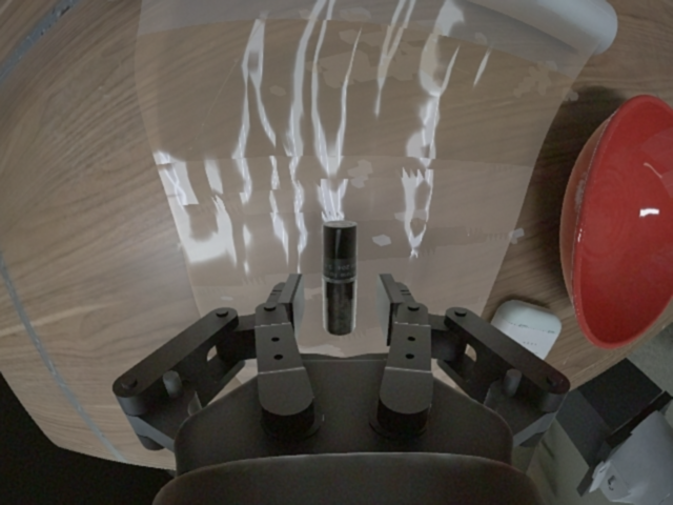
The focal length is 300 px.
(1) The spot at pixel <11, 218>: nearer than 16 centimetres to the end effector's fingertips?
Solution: no
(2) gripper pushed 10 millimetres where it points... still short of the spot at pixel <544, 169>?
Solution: yes
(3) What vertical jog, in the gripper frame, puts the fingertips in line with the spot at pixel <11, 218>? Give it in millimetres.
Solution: 51 millimetres up
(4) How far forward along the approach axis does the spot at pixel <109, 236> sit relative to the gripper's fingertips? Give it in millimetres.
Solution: 19 millimetres
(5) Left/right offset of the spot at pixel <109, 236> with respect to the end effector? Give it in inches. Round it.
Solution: 6 inches to the left
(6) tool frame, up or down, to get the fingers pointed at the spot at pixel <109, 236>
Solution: up
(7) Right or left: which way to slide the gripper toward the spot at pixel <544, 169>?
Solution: right
